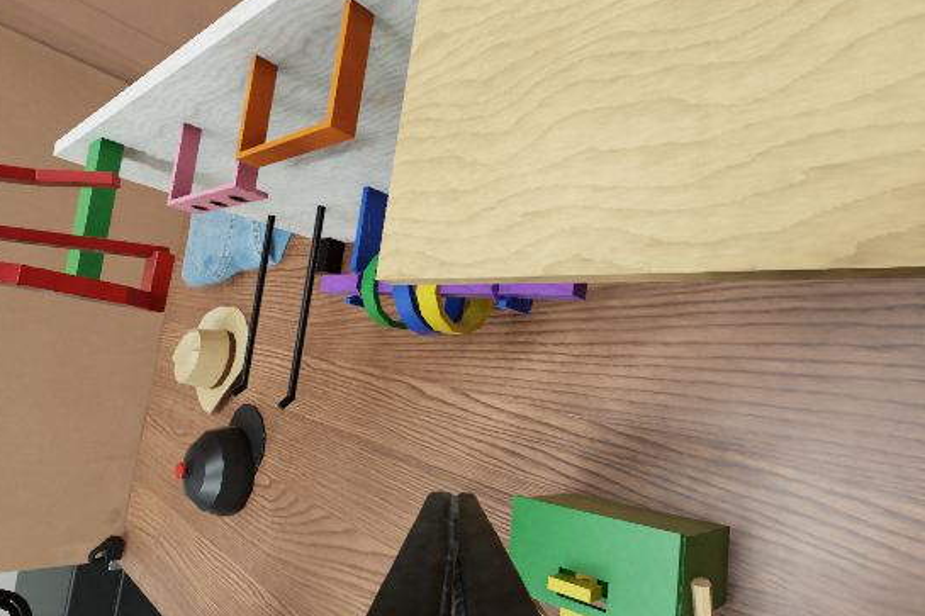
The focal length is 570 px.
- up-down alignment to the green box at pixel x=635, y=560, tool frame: 17.8 centimetres down.
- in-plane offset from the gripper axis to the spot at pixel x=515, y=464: 5.6 centimetres right, then 23.3 centimetres down.
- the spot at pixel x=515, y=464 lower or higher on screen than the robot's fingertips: Higher.
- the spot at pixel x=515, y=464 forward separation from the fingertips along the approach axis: 29.2 centimetres.
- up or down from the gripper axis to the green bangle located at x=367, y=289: Down.
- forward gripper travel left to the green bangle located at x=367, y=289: 32.5 centimetres.
